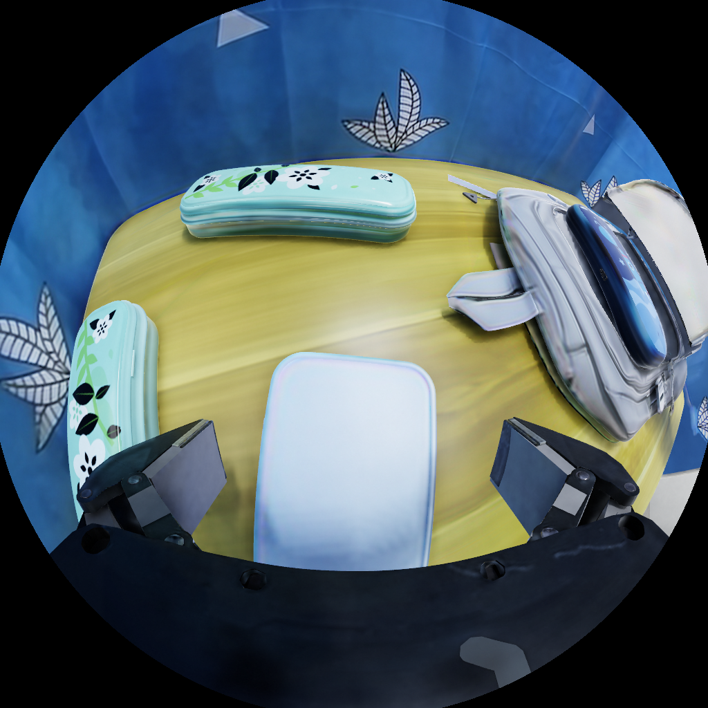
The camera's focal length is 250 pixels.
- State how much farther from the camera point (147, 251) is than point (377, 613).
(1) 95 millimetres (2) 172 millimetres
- 2
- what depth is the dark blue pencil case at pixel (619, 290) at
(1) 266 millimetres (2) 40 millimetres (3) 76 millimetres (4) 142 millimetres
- 4
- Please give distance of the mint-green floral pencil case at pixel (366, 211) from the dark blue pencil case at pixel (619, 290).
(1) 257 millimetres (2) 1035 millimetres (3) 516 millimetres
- 1
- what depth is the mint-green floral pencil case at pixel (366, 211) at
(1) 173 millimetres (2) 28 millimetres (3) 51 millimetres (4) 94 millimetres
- 1
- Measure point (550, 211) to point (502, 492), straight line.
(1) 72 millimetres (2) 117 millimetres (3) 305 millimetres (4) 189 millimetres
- 3
